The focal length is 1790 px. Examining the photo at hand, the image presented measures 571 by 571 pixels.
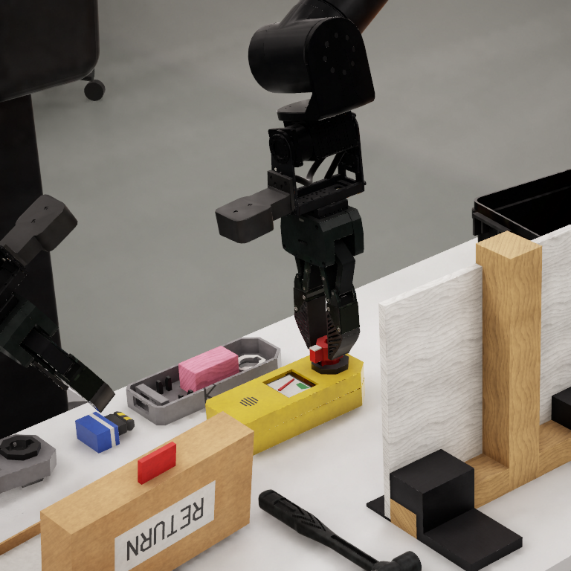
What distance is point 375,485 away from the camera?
1.904 m

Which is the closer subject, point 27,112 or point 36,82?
point 36,82

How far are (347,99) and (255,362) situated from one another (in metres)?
0.422

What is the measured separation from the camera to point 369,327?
7.293 feet

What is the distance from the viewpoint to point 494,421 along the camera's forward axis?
73.21 inches

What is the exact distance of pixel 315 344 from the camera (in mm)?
2045

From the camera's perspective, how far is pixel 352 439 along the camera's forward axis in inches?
78.33

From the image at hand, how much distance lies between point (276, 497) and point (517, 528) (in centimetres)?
24.9

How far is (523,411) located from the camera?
1.847 m

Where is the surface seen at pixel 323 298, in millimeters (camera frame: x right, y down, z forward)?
(43, 15, 2034)

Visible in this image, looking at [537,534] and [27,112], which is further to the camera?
[27,112]

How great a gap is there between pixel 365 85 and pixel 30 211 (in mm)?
375

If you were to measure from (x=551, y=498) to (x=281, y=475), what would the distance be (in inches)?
11.38

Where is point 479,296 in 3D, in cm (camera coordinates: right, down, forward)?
(19.6, 1.1, 180.7)

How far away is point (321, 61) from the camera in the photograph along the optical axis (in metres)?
1.842

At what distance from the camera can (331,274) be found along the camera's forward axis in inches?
77.98
